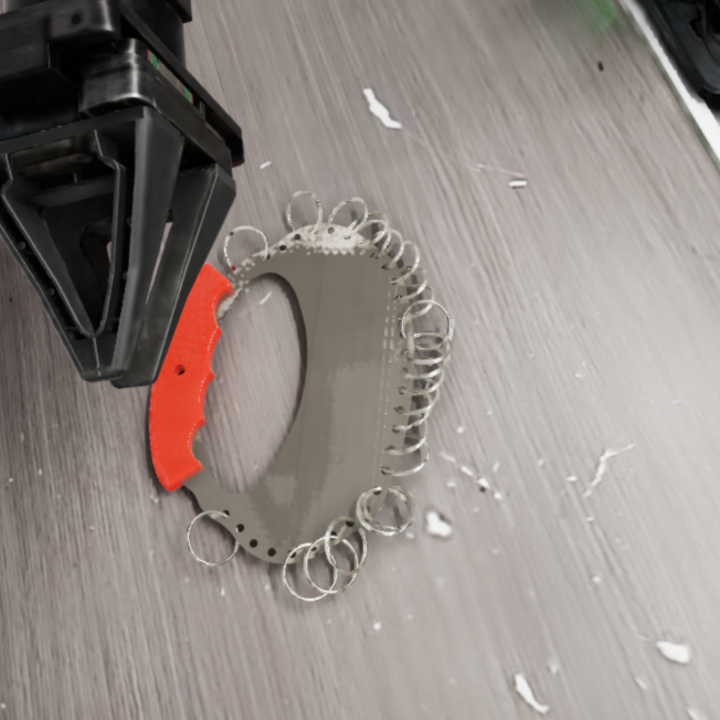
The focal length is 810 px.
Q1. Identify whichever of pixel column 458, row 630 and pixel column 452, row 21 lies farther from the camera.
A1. pixel column 452, row 21

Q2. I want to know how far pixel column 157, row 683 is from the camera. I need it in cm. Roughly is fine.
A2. 34 centimeters

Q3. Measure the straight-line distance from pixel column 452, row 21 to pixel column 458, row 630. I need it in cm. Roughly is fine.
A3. 34 centimeters

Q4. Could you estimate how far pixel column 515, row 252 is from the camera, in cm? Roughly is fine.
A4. 41 centimeters

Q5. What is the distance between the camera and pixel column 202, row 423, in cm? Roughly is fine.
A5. 38 centimeters

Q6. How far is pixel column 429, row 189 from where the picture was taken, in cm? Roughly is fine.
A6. 43 centimeters

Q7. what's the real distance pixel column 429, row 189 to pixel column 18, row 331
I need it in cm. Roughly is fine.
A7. 23 centimeters

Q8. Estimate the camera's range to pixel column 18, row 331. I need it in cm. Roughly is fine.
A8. 42 centimeters

